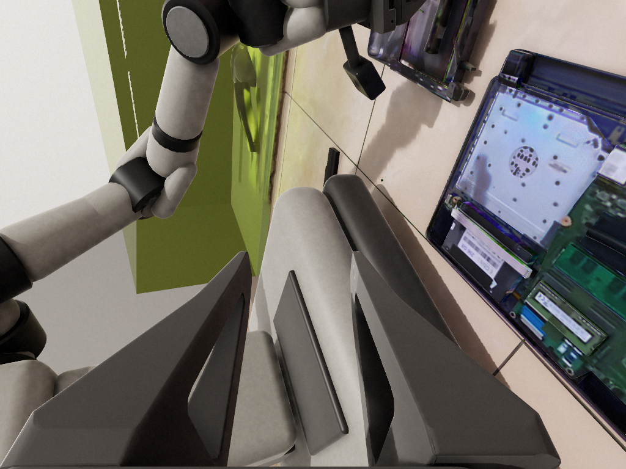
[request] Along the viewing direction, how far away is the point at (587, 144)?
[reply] The camera is separated from the point at (587, 144) by 11.3 in.
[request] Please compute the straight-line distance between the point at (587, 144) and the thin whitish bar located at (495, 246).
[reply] Straight-line distance, the point at (587, 144) to the thin whitish bar located at (495, 246): 4.7 in.
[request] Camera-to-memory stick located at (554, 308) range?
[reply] The z-distance from the camera to the memory stick located at (554, 308) is 12.3 in.
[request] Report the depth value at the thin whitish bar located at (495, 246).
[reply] The camera sees the thin whitish bar located at (495, 246) at a depth of 14.2 in.
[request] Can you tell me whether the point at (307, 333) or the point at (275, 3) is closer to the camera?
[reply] The point at (307, 333) and the point at (275, 3) differ in depth, and the closer of them is the point at (275, 3).
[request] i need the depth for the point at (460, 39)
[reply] Along the camera's viewing axis, the point at (460, 39) is 15.6 in out.
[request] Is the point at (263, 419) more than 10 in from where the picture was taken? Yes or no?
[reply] Yes.
